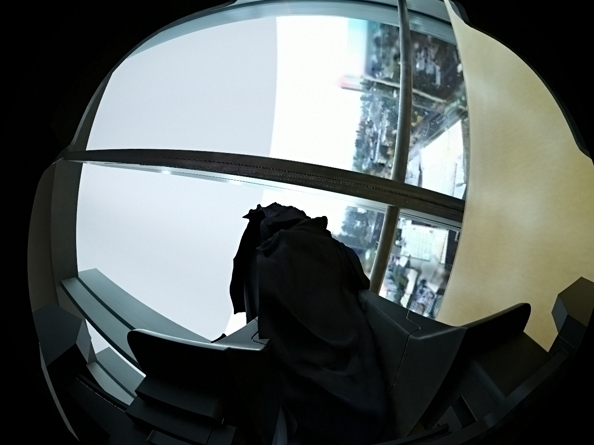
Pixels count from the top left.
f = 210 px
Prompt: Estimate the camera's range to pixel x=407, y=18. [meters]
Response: 0.438 meters

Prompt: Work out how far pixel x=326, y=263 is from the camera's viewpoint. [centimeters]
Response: 8.5 centimeters

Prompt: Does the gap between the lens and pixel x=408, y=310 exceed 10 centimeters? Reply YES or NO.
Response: NO

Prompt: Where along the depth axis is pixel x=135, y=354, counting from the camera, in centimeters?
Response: 3.5 centimeters

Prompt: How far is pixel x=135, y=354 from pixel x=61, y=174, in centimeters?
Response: 191.6 centimeters

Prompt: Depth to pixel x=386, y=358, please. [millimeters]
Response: 63 millimeters

